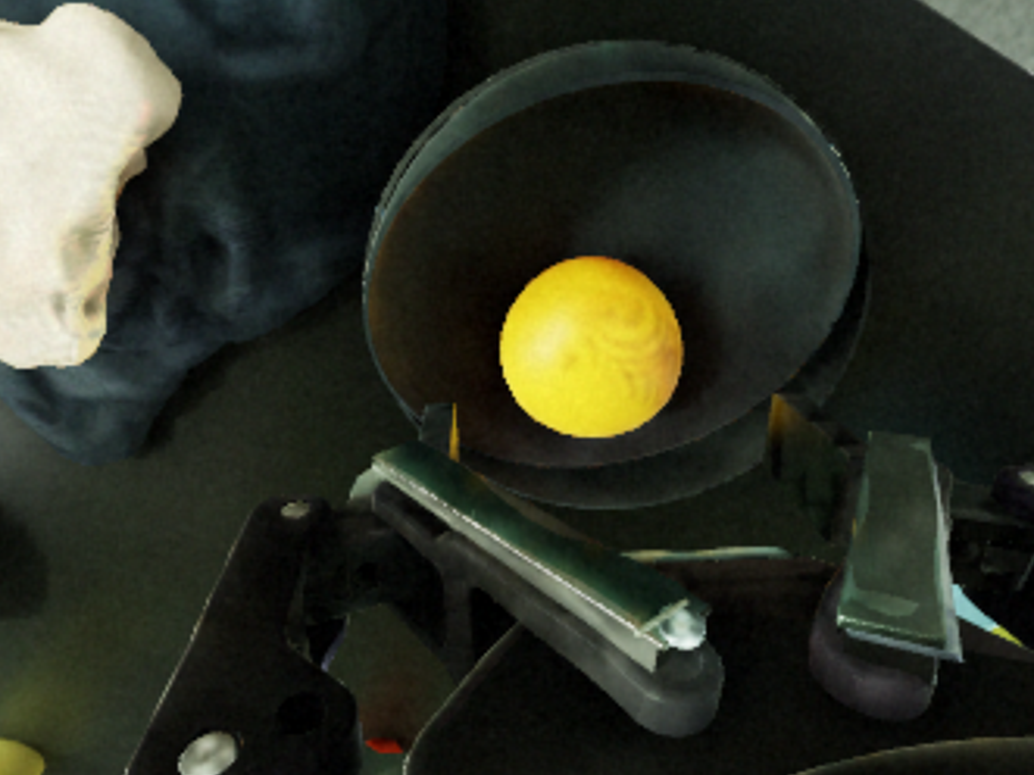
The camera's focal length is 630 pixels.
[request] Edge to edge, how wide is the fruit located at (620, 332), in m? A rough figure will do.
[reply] about 0.07 metres
